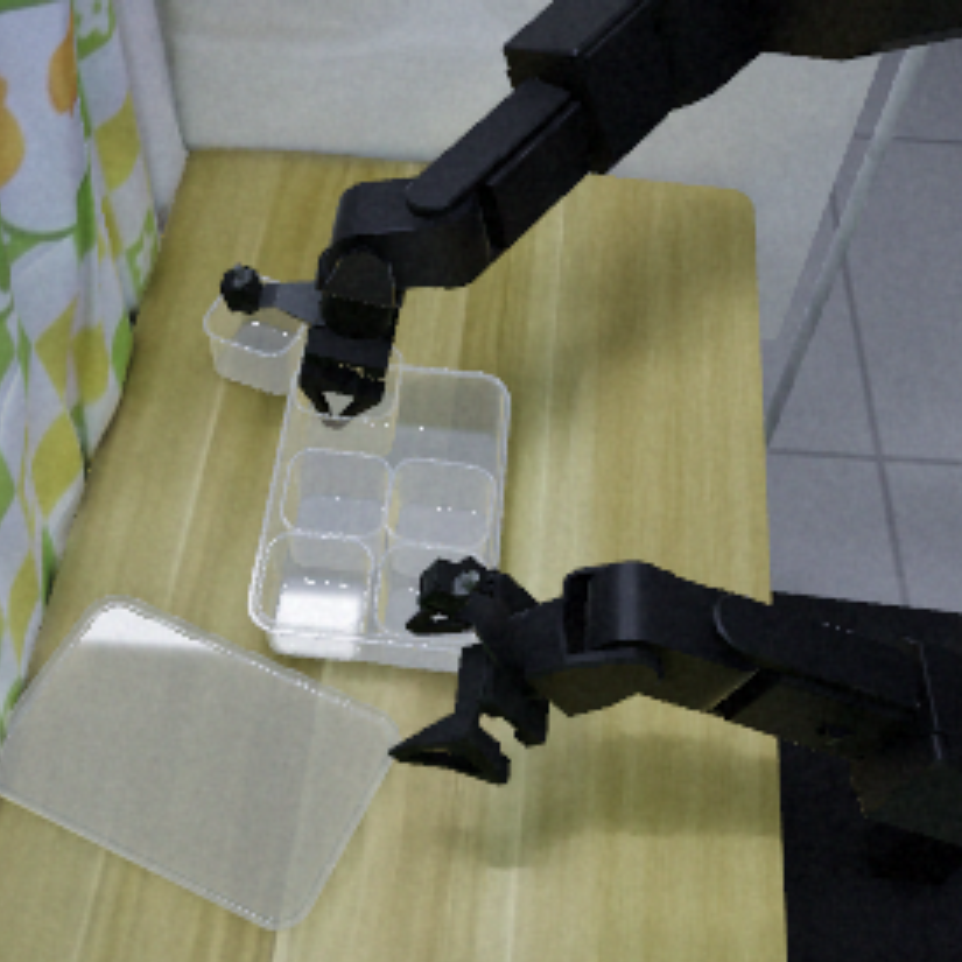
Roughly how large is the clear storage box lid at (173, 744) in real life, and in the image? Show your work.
True span ≈ 28.5 cm
Endpoints: (35, 675), (353, 834)
Span in pixels = √((353 - 35)² + (834 - 675)²) = 356 px
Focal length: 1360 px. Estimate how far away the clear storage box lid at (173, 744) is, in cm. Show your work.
Distance = focal length × true span / span in pixels = 1360 × 28.5 / 356 = 108.9 cm
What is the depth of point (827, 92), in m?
1.359
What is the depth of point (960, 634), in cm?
134.8
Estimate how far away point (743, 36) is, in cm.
105.4
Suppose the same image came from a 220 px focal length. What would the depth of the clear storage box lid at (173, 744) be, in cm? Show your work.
Distance = focal length × true span / span in pixels = 220 × 28.5 / 356 = 17.6 cm
